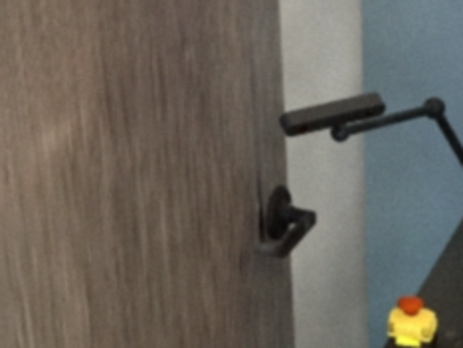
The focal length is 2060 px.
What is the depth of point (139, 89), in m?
2.904
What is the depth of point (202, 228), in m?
3.176
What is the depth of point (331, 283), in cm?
438.0
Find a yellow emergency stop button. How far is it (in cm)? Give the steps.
Pixel: (420, 323)
Endpoints: (388, 331), (436, 331)
Size in pixels = 436 − 388 = 48 px
Actual size ≈ 8.2 cm
Distance from the camera = focal length × actual size / size in pixels = 2060 × 8.2 / 48 = 351.9 cm
